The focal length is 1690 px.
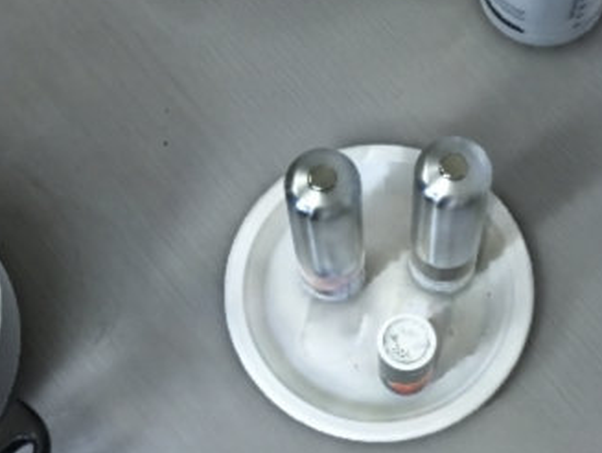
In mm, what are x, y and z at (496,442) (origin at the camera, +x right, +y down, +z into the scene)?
(143, 159, 1240)

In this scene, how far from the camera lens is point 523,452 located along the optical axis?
4.059 ft

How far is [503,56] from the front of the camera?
52.41 inches

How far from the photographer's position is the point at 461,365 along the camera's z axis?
4.120ft

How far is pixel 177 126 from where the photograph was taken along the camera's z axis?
1326 mm

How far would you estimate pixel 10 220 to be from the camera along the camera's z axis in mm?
1309

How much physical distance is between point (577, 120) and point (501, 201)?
0.089m

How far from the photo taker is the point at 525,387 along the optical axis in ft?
4.105

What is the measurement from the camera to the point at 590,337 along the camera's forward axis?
1260 millimetres

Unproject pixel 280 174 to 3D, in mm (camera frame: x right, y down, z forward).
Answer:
(-16, -41, 1310)

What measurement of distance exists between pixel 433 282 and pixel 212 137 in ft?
0.701

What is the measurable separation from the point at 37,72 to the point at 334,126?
24.0 cm

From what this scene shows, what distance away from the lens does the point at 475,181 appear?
42.24 inches

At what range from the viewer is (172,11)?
4.448 ft

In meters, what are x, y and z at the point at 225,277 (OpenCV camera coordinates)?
(-0.057, 0.038, 1.270)
